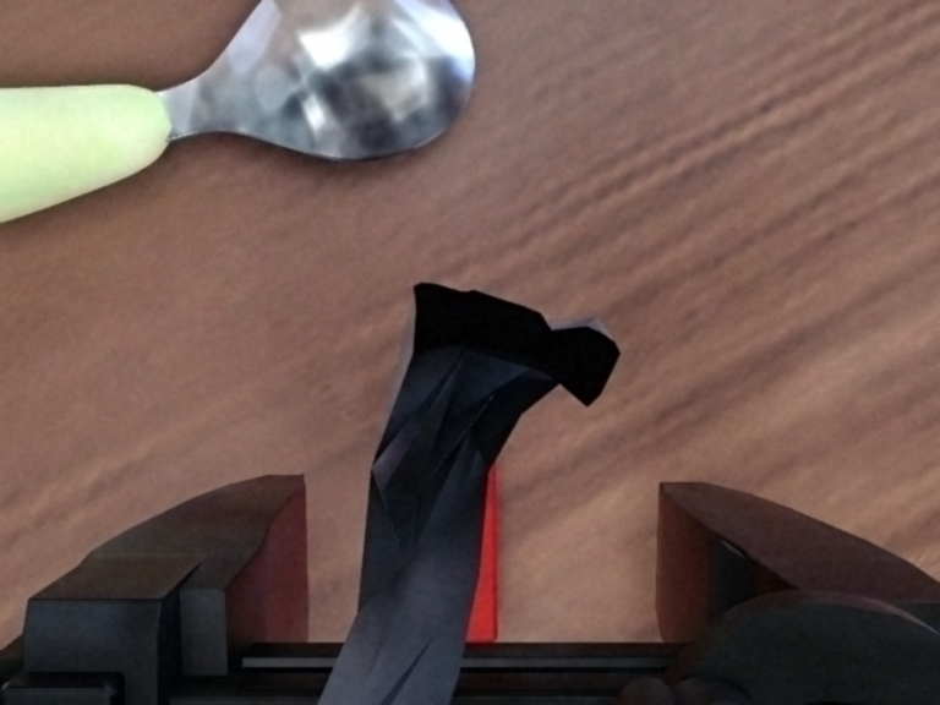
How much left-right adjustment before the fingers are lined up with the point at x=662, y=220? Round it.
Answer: right 3 cm
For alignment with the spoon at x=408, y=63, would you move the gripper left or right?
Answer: left
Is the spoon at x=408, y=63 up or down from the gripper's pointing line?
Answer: up
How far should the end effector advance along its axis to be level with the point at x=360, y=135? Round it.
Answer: 2 cm
